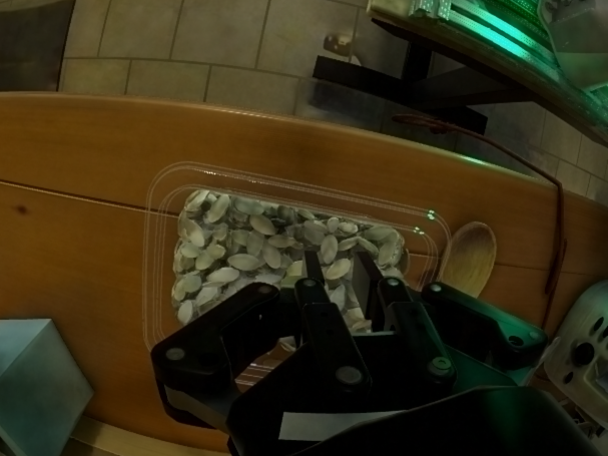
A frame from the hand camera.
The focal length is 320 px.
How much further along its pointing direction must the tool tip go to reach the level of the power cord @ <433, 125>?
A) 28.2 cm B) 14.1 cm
A
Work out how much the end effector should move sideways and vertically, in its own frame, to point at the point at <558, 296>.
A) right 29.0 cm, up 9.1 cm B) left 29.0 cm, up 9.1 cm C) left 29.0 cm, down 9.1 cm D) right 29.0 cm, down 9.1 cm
D
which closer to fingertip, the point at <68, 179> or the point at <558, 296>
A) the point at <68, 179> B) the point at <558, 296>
A
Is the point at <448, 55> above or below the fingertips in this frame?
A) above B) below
A
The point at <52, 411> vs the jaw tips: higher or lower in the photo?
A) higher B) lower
B
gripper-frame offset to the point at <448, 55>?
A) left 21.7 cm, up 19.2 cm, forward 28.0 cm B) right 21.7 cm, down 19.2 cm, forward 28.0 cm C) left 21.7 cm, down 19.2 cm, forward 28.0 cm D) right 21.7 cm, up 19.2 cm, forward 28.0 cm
D
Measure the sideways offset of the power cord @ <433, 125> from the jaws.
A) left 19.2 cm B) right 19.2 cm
B
